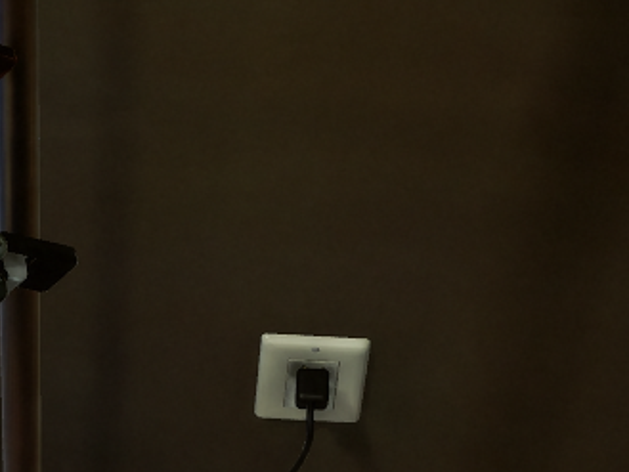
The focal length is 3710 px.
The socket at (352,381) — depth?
8.0 ft
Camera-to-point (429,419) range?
8.2 ft
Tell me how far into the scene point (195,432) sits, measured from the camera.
8.3 ft
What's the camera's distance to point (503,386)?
8.0 ft
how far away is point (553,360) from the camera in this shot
7.9 ft
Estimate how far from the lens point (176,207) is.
7.4 ft
